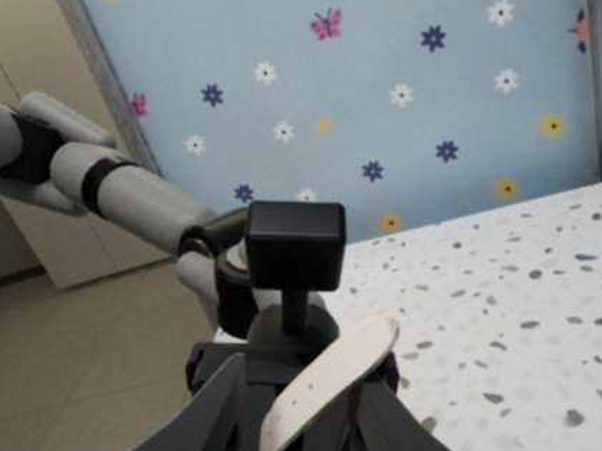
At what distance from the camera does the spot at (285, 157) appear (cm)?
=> 82.7 cm
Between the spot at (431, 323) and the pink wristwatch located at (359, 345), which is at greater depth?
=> the spot at (431, 323)
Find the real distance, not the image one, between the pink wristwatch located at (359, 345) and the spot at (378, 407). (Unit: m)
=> 0.018 m
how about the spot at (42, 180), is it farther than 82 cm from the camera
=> no
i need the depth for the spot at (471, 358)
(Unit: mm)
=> 506 mm
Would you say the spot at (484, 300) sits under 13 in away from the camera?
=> no
